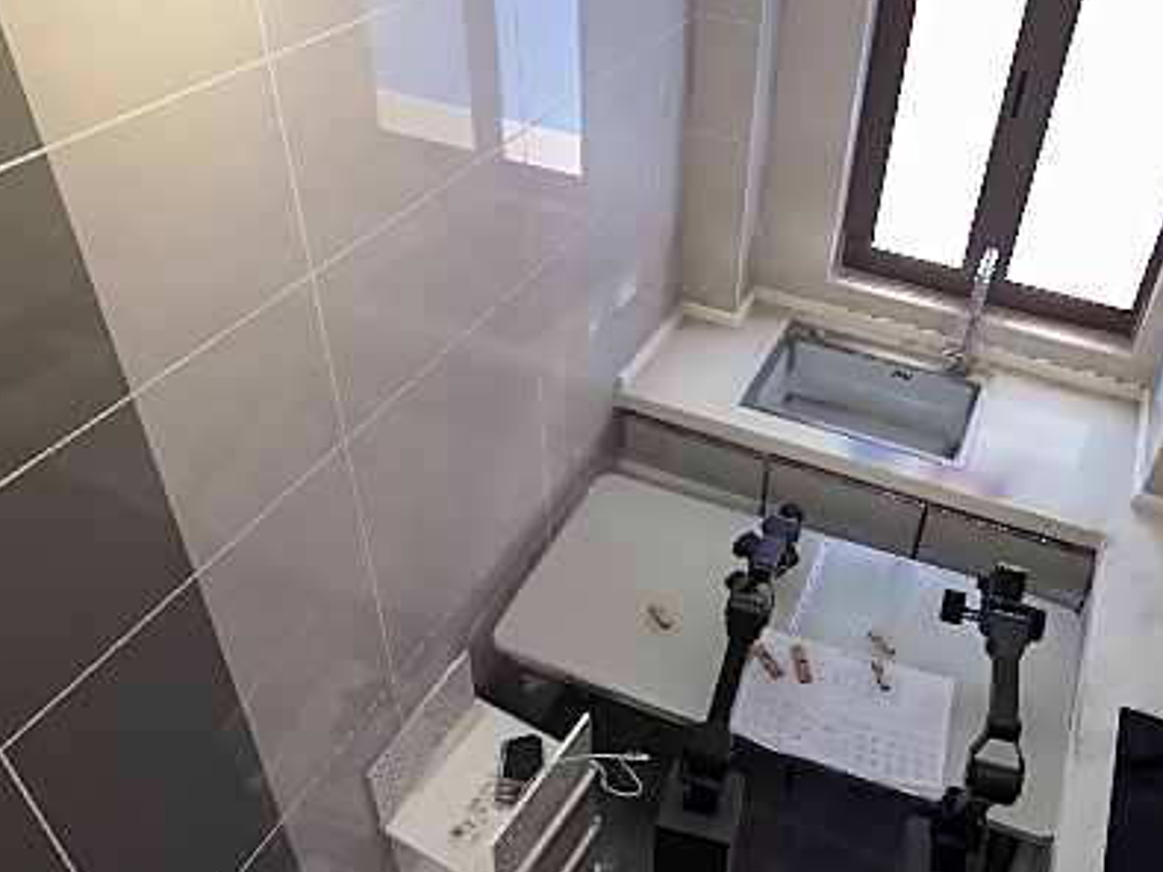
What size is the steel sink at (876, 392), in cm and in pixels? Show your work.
Real span ≈ 60.1 cm
Endpoints: (765, 361), (980, 422)
Span in the image = √((980 - 765)² + (422 - 361)²) = 223 px
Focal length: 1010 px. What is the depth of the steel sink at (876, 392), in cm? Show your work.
Depth = focal length × real span / span in the image = 1010 × 60.1 / 223 = 272.2 cm
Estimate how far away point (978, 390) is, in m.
2.807
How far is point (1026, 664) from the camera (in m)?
2.213
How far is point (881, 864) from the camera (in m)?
2.553
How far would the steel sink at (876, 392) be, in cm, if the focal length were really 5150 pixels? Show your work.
Depth = focal length × real span / span in the image = 5150 × 60.1 / 223 = 1388.0 cm
